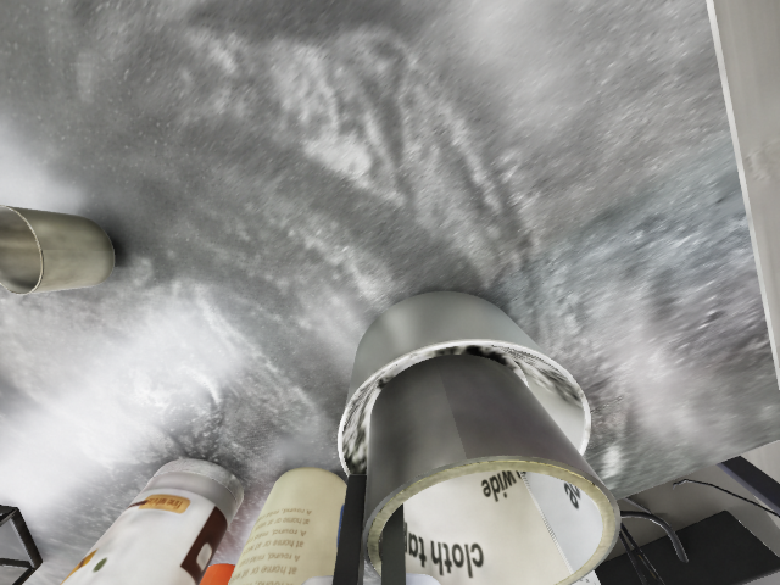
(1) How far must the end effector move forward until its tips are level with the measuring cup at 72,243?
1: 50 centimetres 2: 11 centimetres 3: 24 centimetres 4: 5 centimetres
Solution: 4
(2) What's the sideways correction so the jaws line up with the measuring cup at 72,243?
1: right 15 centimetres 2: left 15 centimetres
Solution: 2
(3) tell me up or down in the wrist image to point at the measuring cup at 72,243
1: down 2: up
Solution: 2
